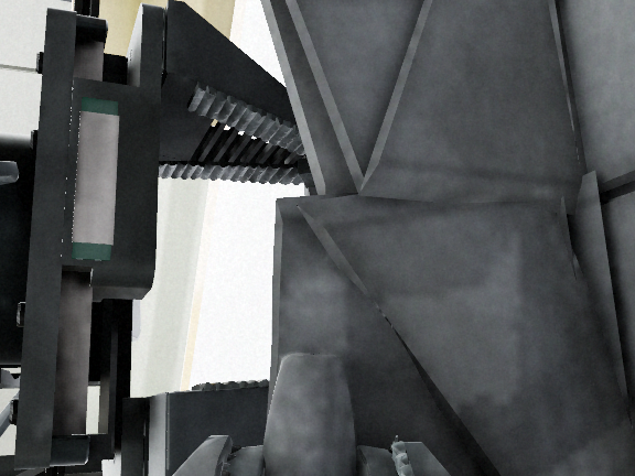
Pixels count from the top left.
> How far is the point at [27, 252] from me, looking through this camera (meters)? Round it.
Approx. 0.14 m
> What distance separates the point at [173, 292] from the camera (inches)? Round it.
Approx. 69 in
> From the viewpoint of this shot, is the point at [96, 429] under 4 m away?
Yes
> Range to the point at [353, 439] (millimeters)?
Approx. 94 mm
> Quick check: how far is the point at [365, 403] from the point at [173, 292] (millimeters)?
Approx. 1680 mm
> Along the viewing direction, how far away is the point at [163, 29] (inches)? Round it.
Approx. 6 in
